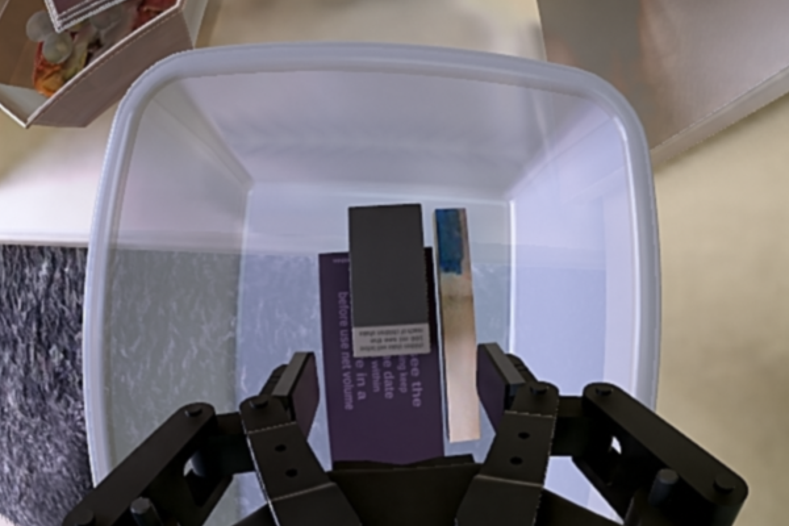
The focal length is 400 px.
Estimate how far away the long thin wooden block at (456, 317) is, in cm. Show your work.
Physical size ≈ 13.2 cm
Edges: (449, 207), (464, 440)
Apparent size = √((464 − 449)² + (440 − 207)²) = 233 px
Depth = focal length × physical size ÷ apparent size = 400 × 13.2 ÷ 233 = 22.7 cm
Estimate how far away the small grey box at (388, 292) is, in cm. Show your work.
Physical size ≈ 7.2 cm
Edges: (383, 205), (392, 354)
Apparent size = √((392 − 383)² + (354 − 205)²) = 149 px
Depth = focal length × physical size ÷ apparent size = 400 × 7.2 ÷ 149 = 19.3 cm
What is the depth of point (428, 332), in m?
0.187
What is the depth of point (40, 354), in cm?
27.6
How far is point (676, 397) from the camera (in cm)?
15.5
